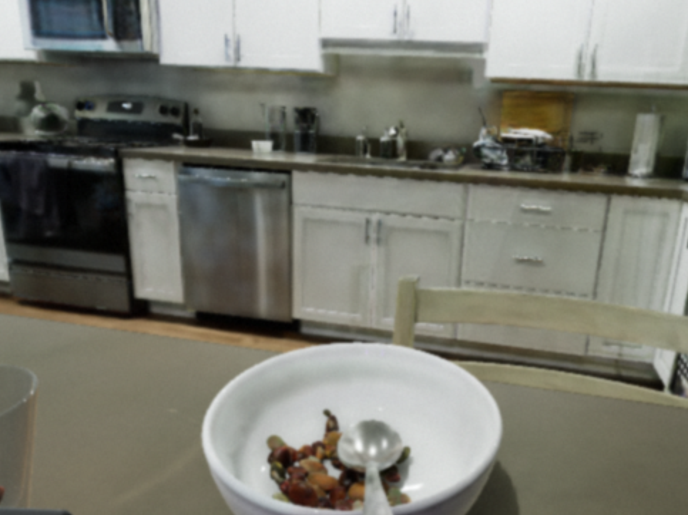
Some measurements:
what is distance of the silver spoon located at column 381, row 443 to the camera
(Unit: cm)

32.2 centimeters.

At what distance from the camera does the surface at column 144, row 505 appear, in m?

0.325 meters.

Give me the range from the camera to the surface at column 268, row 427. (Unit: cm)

33.4 centimeters.

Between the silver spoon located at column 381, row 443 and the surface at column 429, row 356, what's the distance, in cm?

6.5 centimeters.

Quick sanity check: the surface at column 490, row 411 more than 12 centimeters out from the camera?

Yes.

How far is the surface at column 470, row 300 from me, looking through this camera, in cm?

64.9 centimeters.

